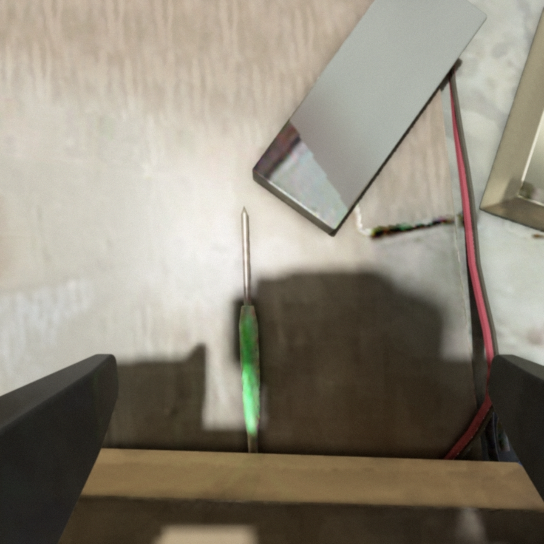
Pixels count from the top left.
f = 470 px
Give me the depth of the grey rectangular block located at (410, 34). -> 0.194 m
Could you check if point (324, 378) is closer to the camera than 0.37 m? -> yes
